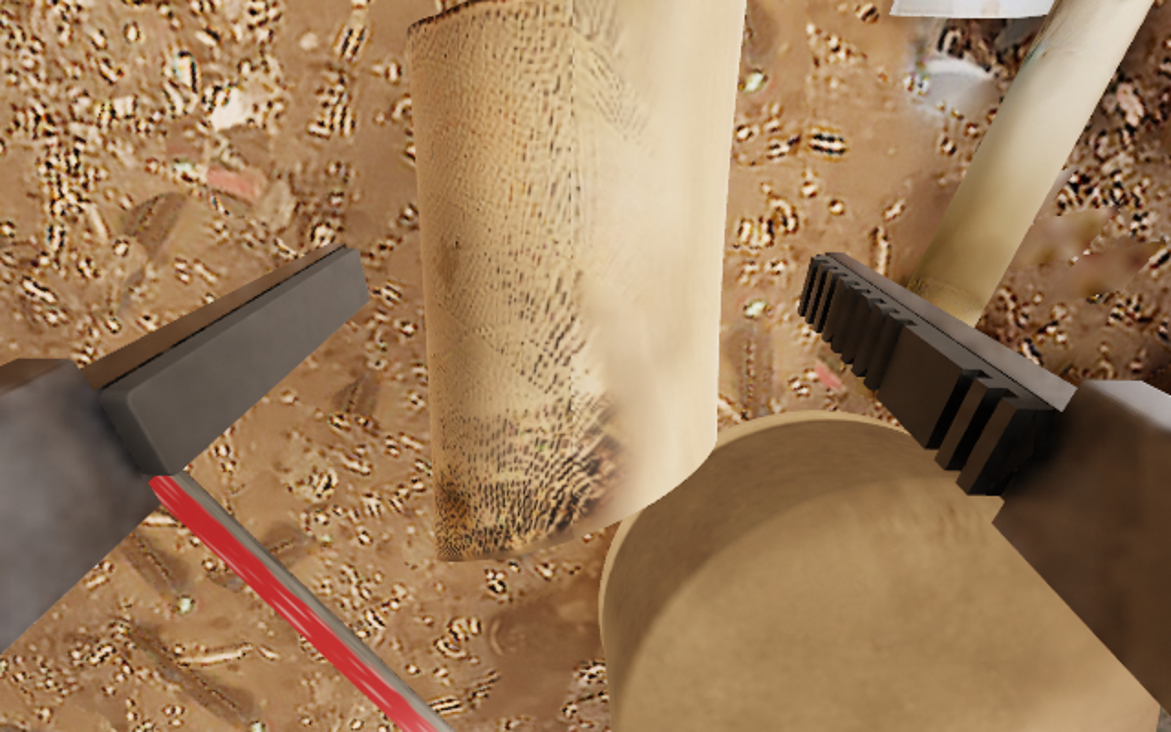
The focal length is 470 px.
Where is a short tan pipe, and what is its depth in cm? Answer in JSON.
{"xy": [540, 226], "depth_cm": 10.4}
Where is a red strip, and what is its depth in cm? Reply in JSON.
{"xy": [355, 654], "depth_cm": 21.7}
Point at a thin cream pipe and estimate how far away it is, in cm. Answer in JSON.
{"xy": [1031, 134], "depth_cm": 16.5}
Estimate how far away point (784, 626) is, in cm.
13.9
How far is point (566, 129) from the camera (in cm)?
9.9
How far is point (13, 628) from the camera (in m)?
0.041
